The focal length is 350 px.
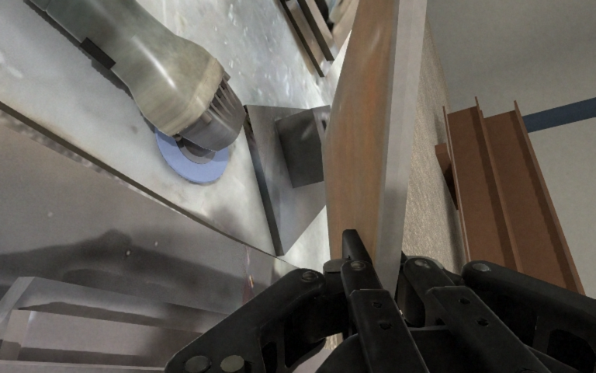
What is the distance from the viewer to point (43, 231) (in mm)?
244

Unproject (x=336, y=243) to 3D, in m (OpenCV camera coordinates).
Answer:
(0.025, 0.037, 0.226)

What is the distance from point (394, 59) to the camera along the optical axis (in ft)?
0.342

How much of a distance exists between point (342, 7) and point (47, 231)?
2.407 feet

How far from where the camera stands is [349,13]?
0.790 m

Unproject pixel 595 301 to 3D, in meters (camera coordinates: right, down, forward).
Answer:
(0.084, 0.032, 0.099)

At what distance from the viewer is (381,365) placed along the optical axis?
73mm

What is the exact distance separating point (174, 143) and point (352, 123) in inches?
10.00

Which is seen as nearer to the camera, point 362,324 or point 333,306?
point 362,324

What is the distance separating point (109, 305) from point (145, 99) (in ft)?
0.584

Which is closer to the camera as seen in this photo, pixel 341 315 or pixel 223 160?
pixel 341 315

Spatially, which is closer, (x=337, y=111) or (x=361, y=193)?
(x=361, y=193)

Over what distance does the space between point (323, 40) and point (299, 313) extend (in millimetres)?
701

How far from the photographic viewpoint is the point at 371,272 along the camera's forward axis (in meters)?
0.119

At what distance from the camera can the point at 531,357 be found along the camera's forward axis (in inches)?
2.94

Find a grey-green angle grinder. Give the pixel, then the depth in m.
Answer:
(111, 27), 0.271 m

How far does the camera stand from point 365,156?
0.142 m

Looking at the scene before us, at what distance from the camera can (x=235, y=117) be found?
350mm
